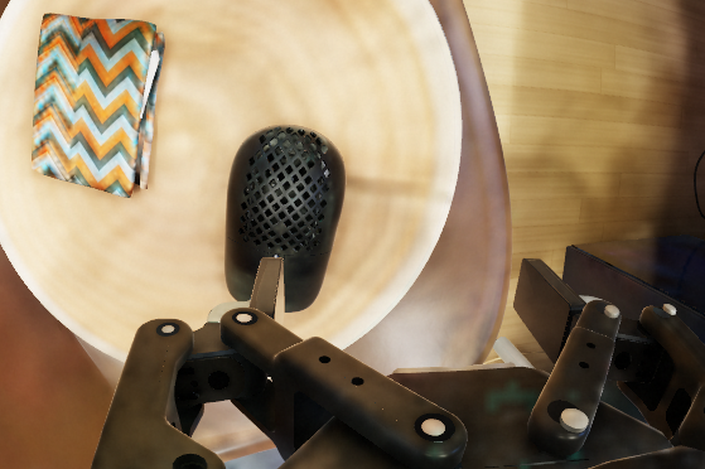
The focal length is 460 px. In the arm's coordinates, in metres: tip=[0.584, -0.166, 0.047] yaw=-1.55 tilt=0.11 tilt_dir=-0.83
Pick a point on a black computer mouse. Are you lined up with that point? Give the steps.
Black computer mouse: pixel (278, 167)
Going straight down, the gripper lands at: (351, 203)
Gap right in the picture: about -0.044 m
Gap up in the picture: about 0.025 m
Picture right, in the arm's axes = (cos(yaw), sin(yaw)) = (cos(-1.55), sin(-1.55)) = (0.021, -1.000)
Picture up, in the arm's axes = (-sin(yaw), cos(yaw)) = (1.000, 0.021)
Move = gap right * picture right + gap up * picture up = -0.044 * (0.021, -1.000) + 0.025 * (1.000, 0.021) = (0.024, 0.045) m
New position = tip + move = (0.584, -0.166) + (0.024, 0.045) = (0.608, -0.121) m
Distance to move = sqrt(0.024^2 + 0.045^2) = 0.051 m
Lined up (within 0.02 m)? 0.051 >= 0.02, so no
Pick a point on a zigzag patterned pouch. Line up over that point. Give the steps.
Zigzag patterned pouch: pixel (116, 86)
Going straight down, the gripper lands at: (351, 203)
Gap right in the picture: about -0.136 m
Gap up in the picture: about 0.071 m
Picture right, in the arm's axes = (cos(yaw), sin(yaw)) = (cos(-1.55), sin(-1.55)) = (0.021, -1.000)
Picture up, in the arm's axes = (-sin(yaw), cos(yaw)) = (1.000, 0.021)
Move = gap right * picture right + gap up * picture up = -0.136 * (0.021, -1.000) + 0.071 * (1.000, 0.021) = (0.068, 0.137) m
New position = tip + move = (0.584, -0.166) + (0.068, 0.137) = (0.652, -0.029) m
Distance to move = sqrt(0.068^2 + 0.137^2) = 0.153 m
Lined up before the move (within 0.02 m)? 0.153 >= 0.02, so no
